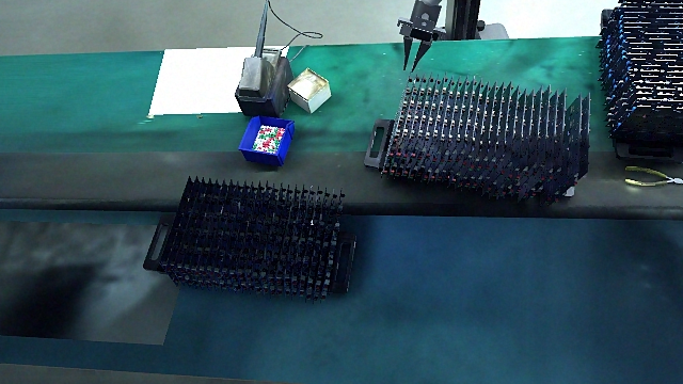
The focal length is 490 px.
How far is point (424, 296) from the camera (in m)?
1.06
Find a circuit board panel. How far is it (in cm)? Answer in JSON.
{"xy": [407, 92], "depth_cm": 111.8}
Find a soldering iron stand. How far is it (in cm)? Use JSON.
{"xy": [260, 69], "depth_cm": 123.2}
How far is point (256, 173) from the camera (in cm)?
126.9
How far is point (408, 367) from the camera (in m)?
1.00
